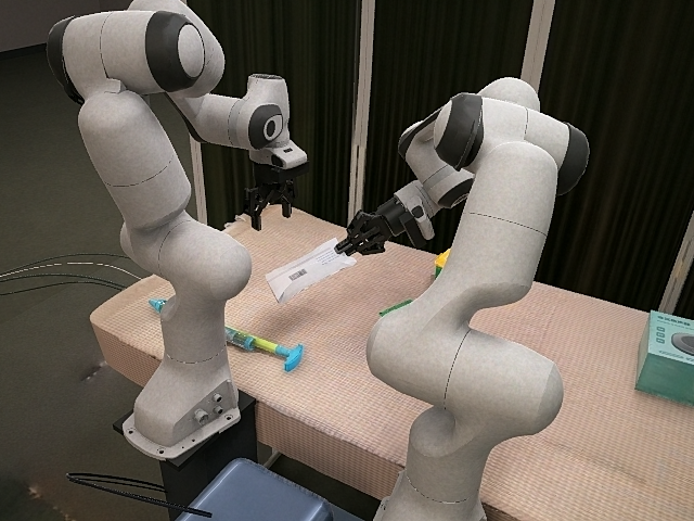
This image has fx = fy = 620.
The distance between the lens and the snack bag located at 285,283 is 132.8 cm.
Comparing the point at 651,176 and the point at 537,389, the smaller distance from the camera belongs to the point at 537,389.
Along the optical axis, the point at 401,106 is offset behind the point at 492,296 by 130.0 cm.
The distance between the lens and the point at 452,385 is 75.4 cm.
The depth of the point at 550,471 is 109.3 cm.
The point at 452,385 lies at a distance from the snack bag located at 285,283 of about 63.8 cm.
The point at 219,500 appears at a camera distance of 98.5 cm.
